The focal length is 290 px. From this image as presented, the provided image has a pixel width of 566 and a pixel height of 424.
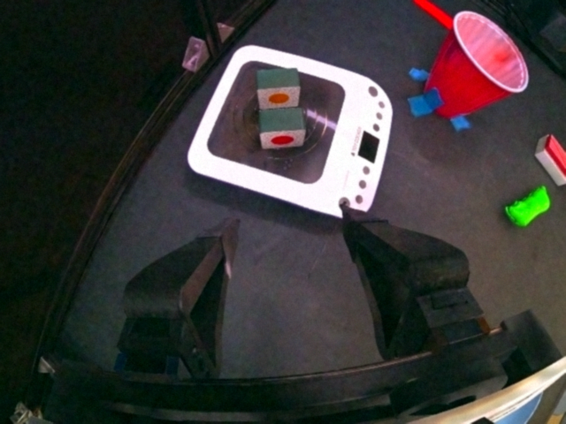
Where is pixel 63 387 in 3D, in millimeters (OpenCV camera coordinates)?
(-62, 49, 52)

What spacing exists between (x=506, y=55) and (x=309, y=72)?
230 mm

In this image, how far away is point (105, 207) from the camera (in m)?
0.263

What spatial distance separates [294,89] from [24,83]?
8.42 inches

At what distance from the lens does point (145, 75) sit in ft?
0.772

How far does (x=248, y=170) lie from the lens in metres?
0.254

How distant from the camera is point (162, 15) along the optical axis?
201 millimetres

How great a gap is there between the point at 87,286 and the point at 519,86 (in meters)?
0.513

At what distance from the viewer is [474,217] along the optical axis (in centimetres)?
28.4

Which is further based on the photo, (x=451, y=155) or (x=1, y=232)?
(x=451, y=155)

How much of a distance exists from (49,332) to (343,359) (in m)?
0.352

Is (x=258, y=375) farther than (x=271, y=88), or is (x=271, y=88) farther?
(x=258, y=375)

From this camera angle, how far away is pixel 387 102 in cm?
27.6

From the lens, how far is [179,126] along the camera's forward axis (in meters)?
0.294

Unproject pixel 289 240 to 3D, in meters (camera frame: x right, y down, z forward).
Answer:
(0.007, 0.028, 0.279)

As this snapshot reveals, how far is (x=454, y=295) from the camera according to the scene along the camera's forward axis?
0.240 ft

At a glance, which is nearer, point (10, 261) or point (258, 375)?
point (10, 261)
